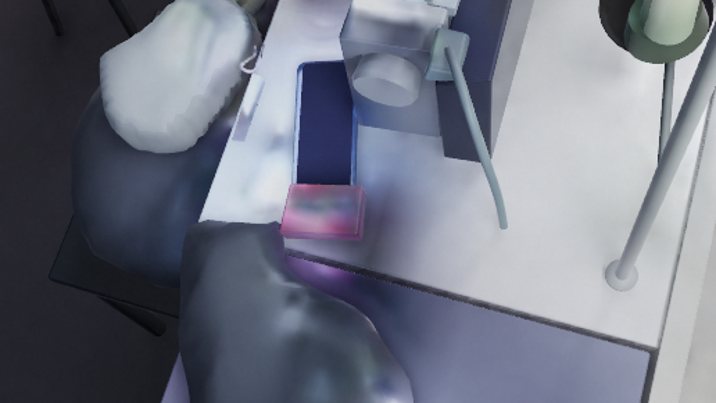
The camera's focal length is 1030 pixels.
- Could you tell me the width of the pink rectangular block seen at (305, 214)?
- It measures about 6.3 centimeters.
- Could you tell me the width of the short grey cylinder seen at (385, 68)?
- It measures about 6.7 centimeters.
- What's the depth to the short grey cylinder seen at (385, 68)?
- About 104.2 centimeters.
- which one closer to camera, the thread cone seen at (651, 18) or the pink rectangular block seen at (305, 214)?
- the thread cone
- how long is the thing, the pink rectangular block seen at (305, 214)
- About 9.1 centimeters, I think.
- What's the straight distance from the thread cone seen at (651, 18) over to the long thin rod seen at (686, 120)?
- 13.3 centimeters or so.
